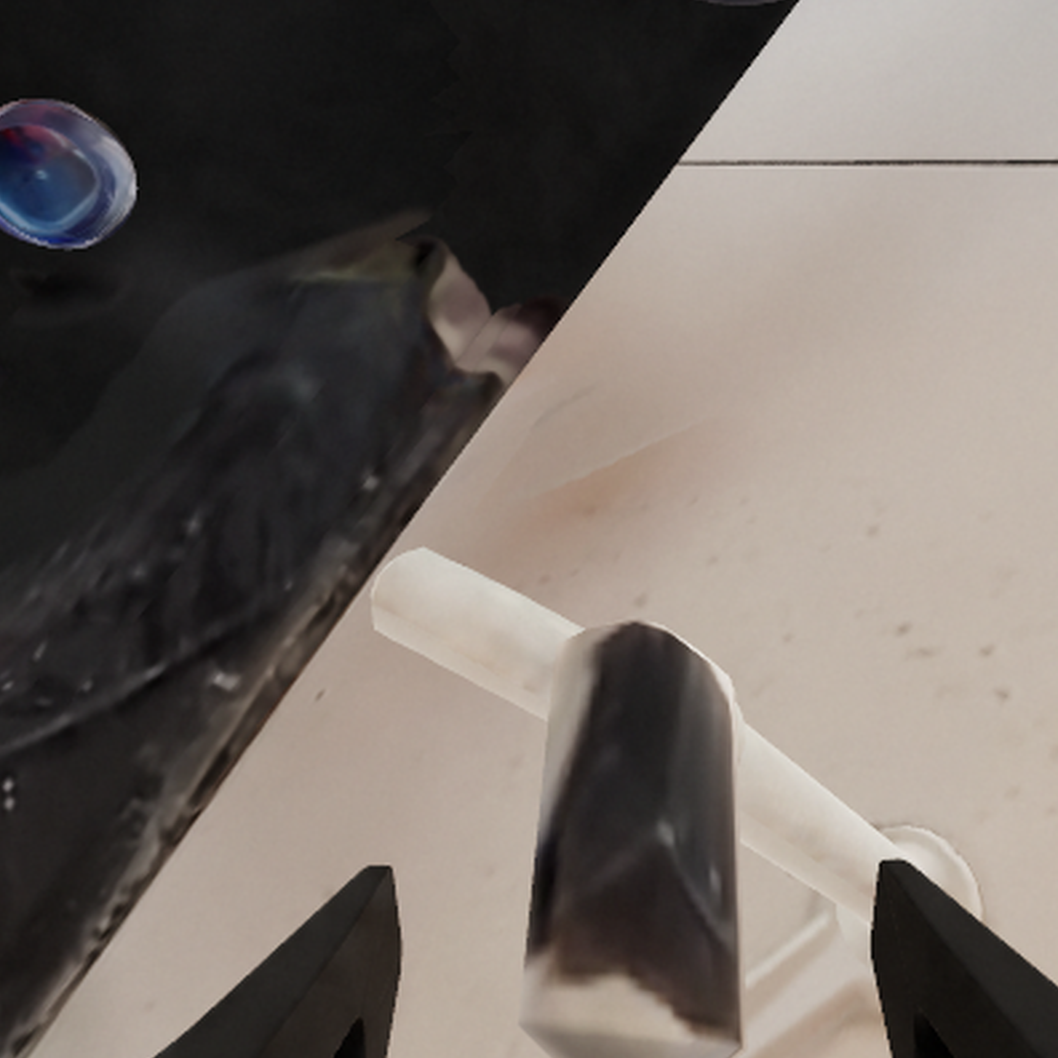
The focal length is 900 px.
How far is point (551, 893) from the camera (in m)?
0.099
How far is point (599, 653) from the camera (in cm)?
11.4
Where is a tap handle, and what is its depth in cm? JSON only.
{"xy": [623, 832], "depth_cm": 9.9}
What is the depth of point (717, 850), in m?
0.109
